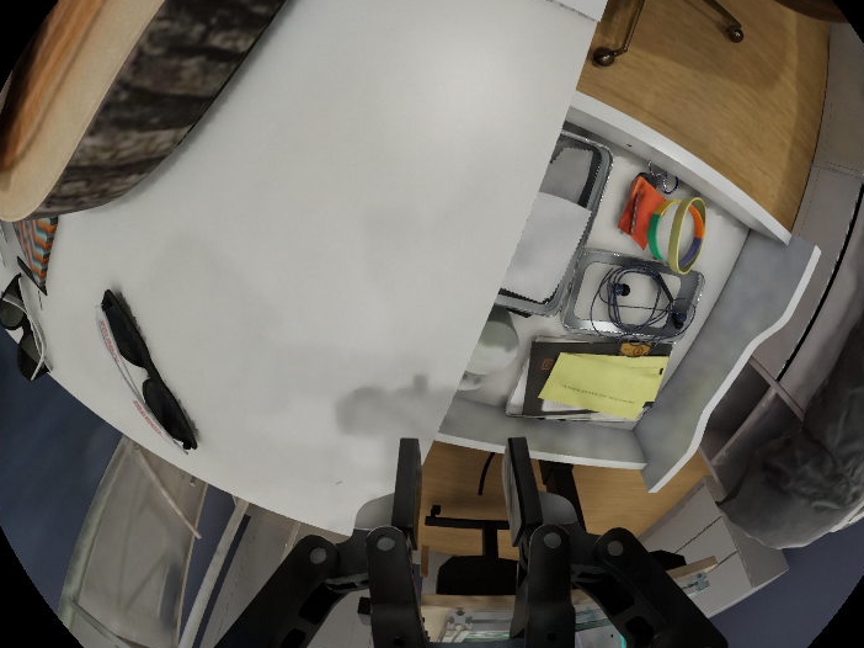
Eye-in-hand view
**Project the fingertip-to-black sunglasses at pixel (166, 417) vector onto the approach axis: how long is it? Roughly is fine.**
6 centimeters.

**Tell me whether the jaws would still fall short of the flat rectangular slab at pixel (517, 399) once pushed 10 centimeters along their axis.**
Yes.

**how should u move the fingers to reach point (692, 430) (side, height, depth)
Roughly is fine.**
Right by 26 centimeters, down by 14 centimeters, forward by 11 centimeters.

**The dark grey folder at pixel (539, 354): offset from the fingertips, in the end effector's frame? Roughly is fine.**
Right by 9 centimeters, down by 8 centimeters, forward by 18 centimeters.

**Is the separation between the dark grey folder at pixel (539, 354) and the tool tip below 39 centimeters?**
Yes.

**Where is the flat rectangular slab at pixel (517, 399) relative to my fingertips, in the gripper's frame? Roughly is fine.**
Right by 7 centimeters, down by 14 centimeters, forward by 18 centimeters.

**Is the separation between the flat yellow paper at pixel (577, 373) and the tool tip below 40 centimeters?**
Yes.

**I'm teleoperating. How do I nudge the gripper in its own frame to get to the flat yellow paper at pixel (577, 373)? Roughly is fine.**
Right by 13 centimeters, down by 10 centimeters, forward by 17 centimeters.

